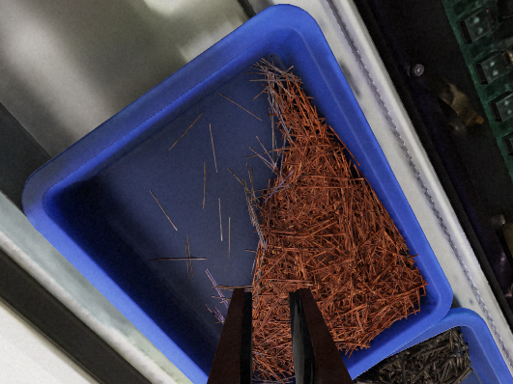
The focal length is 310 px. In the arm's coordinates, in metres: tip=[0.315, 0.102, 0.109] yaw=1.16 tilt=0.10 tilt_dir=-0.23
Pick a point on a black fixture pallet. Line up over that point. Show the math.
Black fixture pallet: pixel (506, 238)
Spot straight below the gripper: (263, 223)
Error right in the image ~ 0.185 m
Error up in the image ~ -0.022 m
Image right, in the arm's axes = (cos(yaw), sin(yaw)) = (cos(1.16), sin(1.16)) = (0.399, 0.917)
Image up, in the arm's axes = (-sin(yaw), cos(yaw)) = (-0.917, 0.399)
Move = error right * image right + error up * image up = 0.185 * (0.399, 0.917) + (-0.022) * (-0.917, 0.399) = (0.094, 0.161) m
Target = tip + move = (0.315, 0.102) + (0.094, 0.161) = (0.409, 0.263) m
Distance to move = sqrt(0.094**2 + 0.161**2) = 0.186 m
Lined up before moving (within 0.02 m)? 0.186 >= 0.02, so no
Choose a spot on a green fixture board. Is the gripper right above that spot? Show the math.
Green fixture board: pixel (479, 18)
Spot straight below the gripper: (263, 223)
Error right in the image ~ 0.127 m
Error up in the image ~ 0.124 m
Image right, in the arm's axes = (cos(yaw), sin(yaw)) = (cos(1.16), sin(1.16)) = (0.399, 0.917)
Image up, in the arm's axes = (-sin(yaw), cos(yaw)) = (-0.917, 0.399)
Move = error right * image right + error up * image up = 0.127 * (0.399, 0.917) + 0.124 * (-0.917, 0.399) = (-0.063, 0.166) m
Target = tip + move = (0.315, 0.102) + (-0.063, 0.166) = (0.252, 0.268) m
Distance to move = sqrt((-0.063)**2 + 0.166**2) = 0.178 m
Lined up (within 0.02 m)? 0.178 >= 0.02, so no
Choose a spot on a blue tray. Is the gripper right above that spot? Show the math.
Blue tray: pixel (101, 188)
Spot straight below the gripper: (263, 223)
Error right in the image ~ -0.101 m
Error up in the image ~ 0.027 m
Image right, in the arm's axes = (cos(yaw), sin(yaw)) = (cos(1.16), sin(1.16)) = (0.399, 0.917)
Image up, in the arm's axes = (-sin(yaw), cos(yaw)) = (-0.917, 0.399)
Move = error right * image right + error up * image up = -0.101 * (0.399, 0.917) + 0.027 * (-0.917, 0.399) = (-0.065, -0.082) m
Target = tip + move = (0.315, 0.102) + (-0.065, -0.082) = (0.250, 0.020) m
Distance to move = sqrt((-0.065)**2 + (-0.082)**2) = 0.105 m
Lined up (within 0.02 m)? 0.105 >= 0.02, so no
